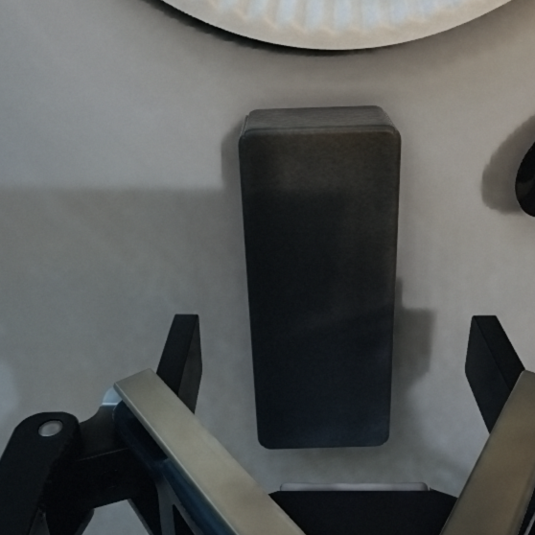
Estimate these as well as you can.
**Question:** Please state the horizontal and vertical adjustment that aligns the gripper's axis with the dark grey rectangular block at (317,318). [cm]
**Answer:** left: 0.4 / down: 1.0

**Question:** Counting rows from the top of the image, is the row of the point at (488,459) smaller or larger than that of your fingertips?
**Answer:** larger

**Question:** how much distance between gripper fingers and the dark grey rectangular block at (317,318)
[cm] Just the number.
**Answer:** 1.9

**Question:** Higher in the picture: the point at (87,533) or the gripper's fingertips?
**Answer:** the gripper's fingertips

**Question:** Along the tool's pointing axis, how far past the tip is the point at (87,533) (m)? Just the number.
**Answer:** 0.042

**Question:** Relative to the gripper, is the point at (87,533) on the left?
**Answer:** yep

